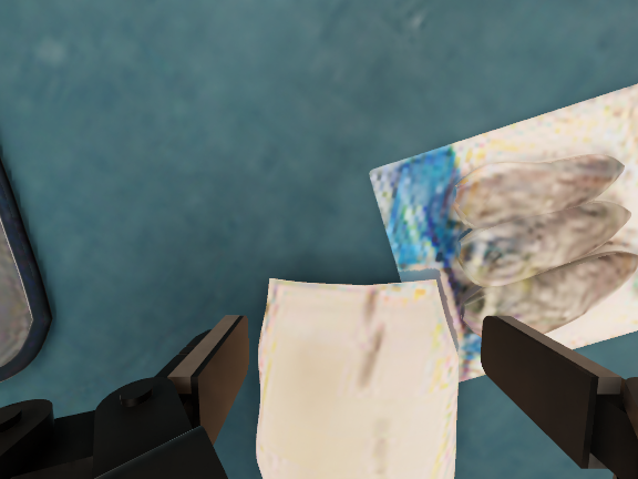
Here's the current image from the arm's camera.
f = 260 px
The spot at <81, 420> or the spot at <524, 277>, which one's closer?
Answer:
the spot at <81, 420>
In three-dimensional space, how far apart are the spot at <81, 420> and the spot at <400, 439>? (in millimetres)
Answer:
122 millimeters
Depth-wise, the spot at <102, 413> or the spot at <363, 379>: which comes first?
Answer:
the spot at <102, 413>
